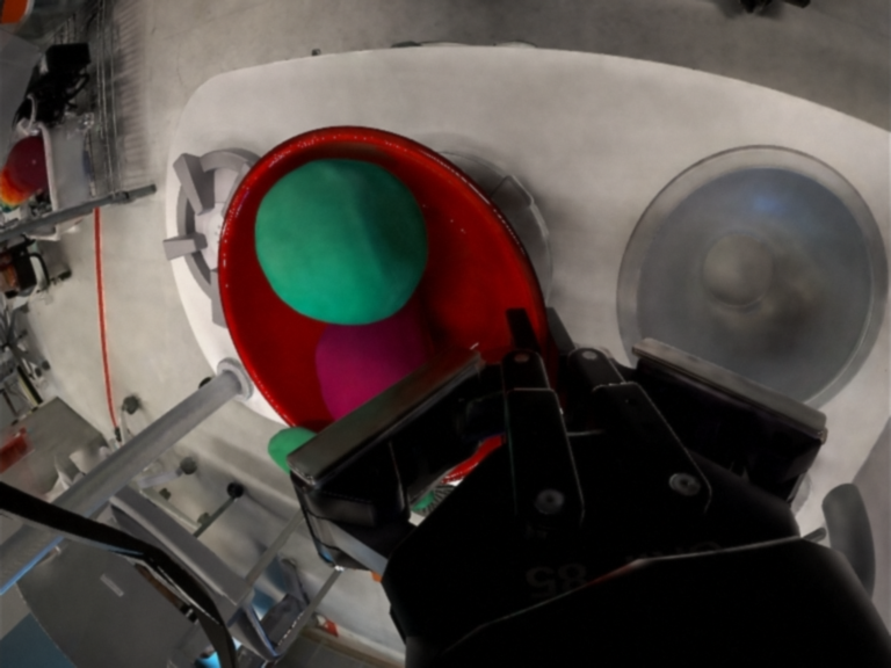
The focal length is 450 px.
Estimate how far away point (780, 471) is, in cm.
7.8
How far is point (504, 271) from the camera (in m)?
0.183
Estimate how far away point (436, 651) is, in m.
0.049
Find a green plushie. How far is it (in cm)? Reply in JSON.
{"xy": [350, 273], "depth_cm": 14.8}
